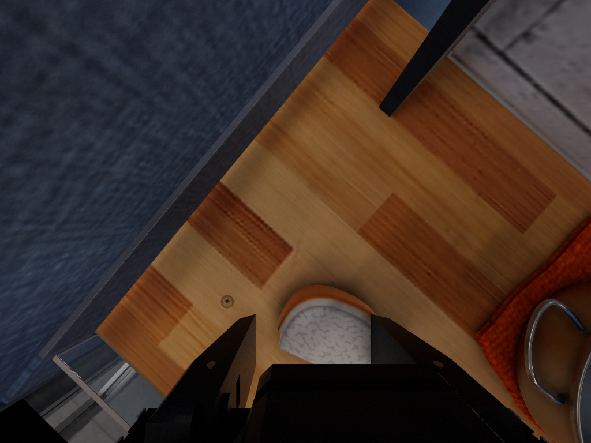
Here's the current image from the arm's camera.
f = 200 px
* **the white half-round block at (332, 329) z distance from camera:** 10 centimetres
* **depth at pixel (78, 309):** 9 centimetres
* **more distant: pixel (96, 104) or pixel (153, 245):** pixel (153, 245)
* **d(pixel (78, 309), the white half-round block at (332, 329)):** 12 centimetres
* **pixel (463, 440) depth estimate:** 2 centimetres
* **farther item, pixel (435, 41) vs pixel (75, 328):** pixel (75, 328)
